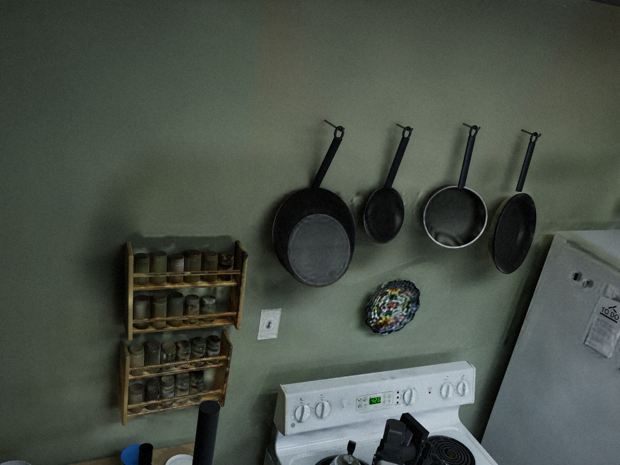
Please report the distance between the lens and the large hanging frying pan at (322, 227). A rough figure will do. Tell me briefly.
Estimated at 1.7 meters.
Can you tell how far the point at (170, 363) is from the camera? A rough figure will do. Answer in a sentence.
I'd say 1.7 meters.
What's the distance to the decorative plate at (390, 313) from the camera position? A rough figure will do. Tell me briefly.
About 2.0 meters from the camera.
How far is the decorative plate at (390, 313) to the point at (258, 462)? A rough figure will do. Answer in a sentence.
My estimate is 0.7 meters.
How far does the camera sit from the point at (248, 204)? A rough figure will do. Tell me briefly.
1.6 meters or so.
Which is closer to the camera if you compare the point at (181, 380) and the point at (258, 462)? Tell me briefly.
The point at (181, 380), I think.
